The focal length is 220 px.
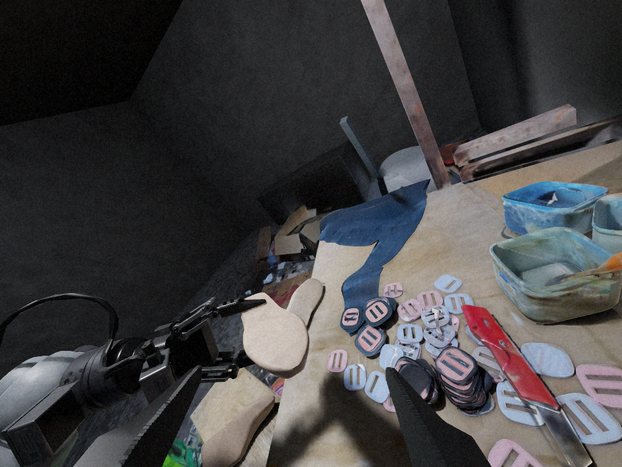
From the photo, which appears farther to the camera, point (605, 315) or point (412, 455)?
point (605, 315)

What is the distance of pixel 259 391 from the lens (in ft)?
1.893

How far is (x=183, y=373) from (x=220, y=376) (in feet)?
0.158

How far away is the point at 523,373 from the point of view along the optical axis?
269 millimetres

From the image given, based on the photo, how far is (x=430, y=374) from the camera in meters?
0.316

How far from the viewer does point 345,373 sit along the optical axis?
407 mm

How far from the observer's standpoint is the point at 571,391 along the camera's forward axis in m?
0.250

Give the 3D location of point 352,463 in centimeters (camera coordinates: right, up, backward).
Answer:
(5.8, -31.9, -30.8)

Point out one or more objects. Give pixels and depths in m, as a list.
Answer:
- open carton (305, 237): 1.888 m
- red utility knife (560, 425): 0.229 m
- black rimmed pink buckle (464, 390): 0.277 m
- blue sheet (339, 227): 0.873 m

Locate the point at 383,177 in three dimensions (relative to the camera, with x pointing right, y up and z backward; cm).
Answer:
(49.1, 38.0, -149.7)

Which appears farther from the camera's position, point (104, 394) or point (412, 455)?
point (104, 394)

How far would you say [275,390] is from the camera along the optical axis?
571mm

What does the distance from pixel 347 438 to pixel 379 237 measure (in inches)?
18.92

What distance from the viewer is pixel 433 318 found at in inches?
15.17

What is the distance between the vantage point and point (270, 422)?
0.495 meters

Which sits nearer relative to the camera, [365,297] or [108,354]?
[108,354]

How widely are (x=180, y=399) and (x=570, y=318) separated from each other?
454 mm

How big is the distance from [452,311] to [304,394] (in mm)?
314
